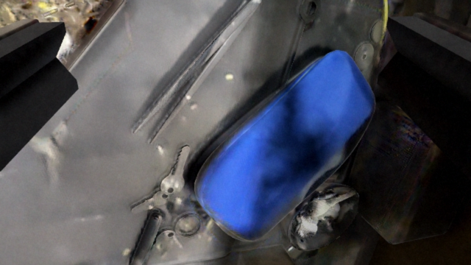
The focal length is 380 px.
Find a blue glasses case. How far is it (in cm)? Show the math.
Pixel: (263, 191)
Endpoints: (210, 217), (365, 79)
Size in the image = √((365 − 210)² + (217 − 79)²) = 208 px
Physical size ≈ 15.9 cm
Depth = focal length × physical size / size in the image = 380 × 15.9 / 208 = 29.0 cm
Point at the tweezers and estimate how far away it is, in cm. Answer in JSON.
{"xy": [226, 40], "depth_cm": 26.3}
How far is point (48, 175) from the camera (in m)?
0.264
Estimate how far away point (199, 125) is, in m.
0.291
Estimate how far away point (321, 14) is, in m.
0.292
